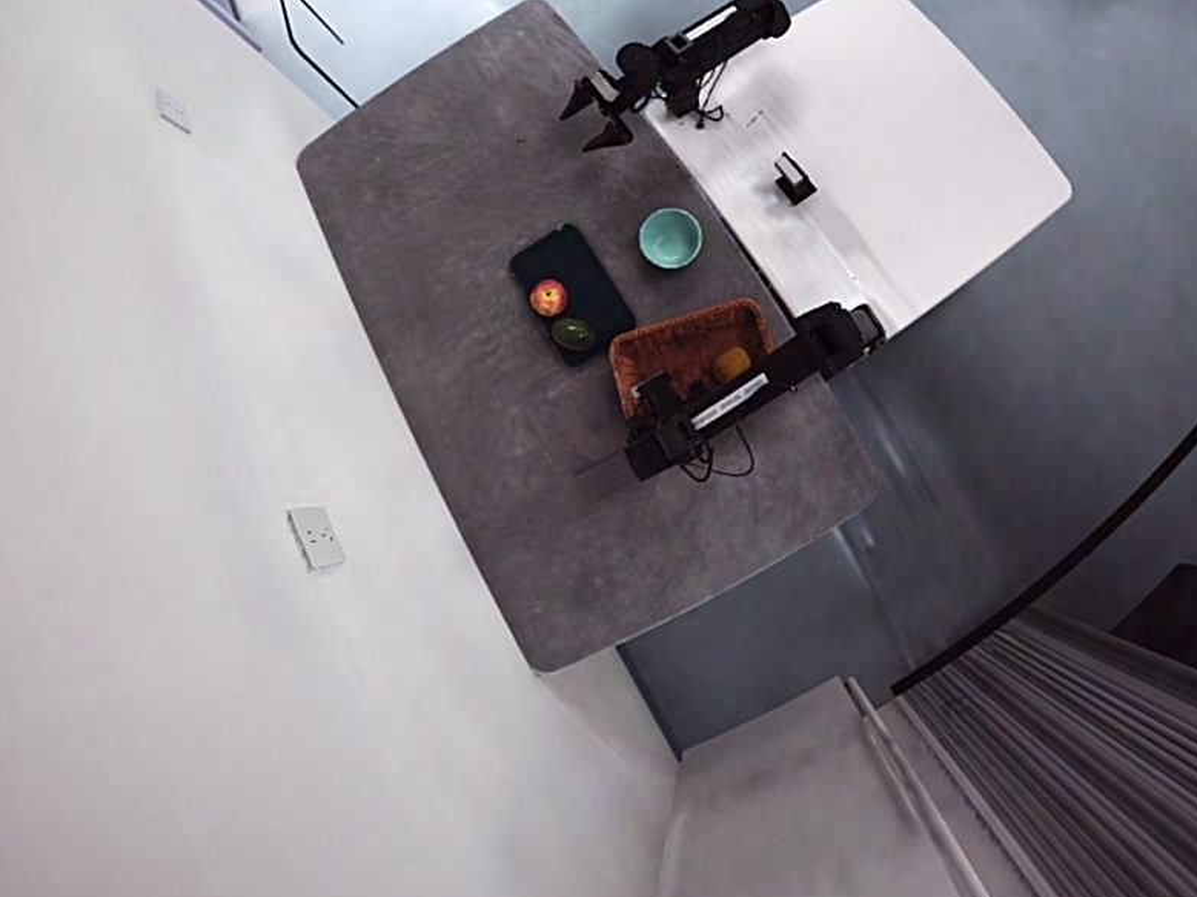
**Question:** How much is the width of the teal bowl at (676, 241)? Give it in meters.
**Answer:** 0.12

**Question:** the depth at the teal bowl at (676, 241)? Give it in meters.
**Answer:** 1.24

